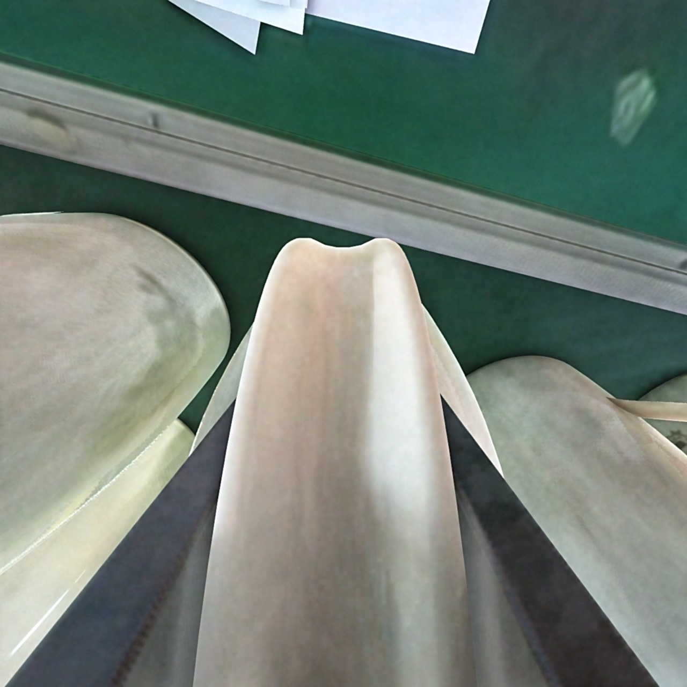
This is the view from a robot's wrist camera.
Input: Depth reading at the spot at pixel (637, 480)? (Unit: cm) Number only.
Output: 13.2
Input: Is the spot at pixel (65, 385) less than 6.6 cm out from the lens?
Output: no
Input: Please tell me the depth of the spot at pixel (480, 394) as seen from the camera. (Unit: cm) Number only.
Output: 21.4
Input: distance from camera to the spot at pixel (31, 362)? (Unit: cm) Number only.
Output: 8.9
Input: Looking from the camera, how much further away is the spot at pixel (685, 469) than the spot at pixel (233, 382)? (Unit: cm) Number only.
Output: 3.9
